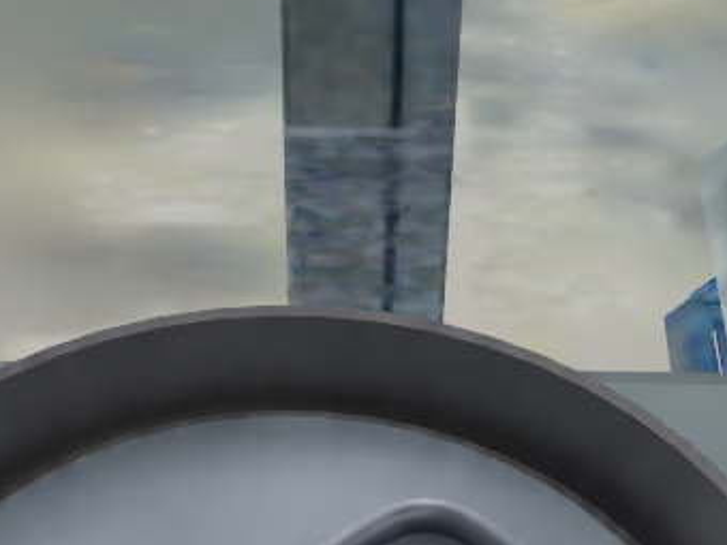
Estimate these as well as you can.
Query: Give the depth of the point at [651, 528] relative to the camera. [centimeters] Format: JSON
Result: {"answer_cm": 8}
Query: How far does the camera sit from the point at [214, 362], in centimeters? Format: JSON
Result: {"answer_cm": 9}
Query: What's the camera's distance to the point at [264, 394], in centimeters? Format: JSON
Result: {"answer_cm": 9}
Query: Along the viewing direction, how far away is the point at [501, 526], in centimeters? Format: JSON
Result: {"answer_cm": 8}
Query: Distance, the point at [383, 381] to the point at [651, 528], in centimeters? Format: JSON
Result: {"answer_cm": 2}
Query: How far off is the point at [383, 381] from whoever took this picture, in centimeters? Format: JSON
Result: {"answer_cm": 9}
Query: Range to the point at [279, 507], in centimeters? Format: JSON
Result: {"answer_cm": 8}
